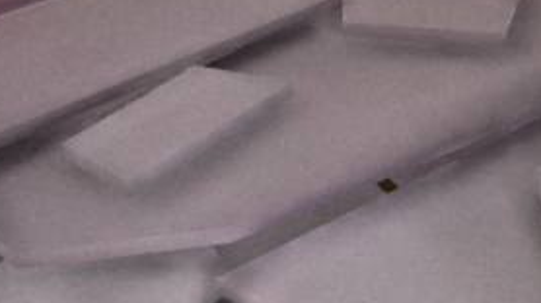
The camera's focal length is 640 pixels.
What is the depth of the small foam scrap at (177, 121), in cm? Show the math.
Physical span ≈ 3.7 cm
Edges: (89, 174), (257, 75)
Span in the image = √((257 − 89)² + (174 − 75)²) = 195 px
Distance from the camera = focal length × physical span ÷ span in the image = 640 × 3.7 ÷ 195 = 12.1 cm
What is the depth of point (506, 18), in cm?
13.4
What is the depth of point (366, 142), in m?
0.11
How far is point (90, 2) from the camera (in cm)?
16.3
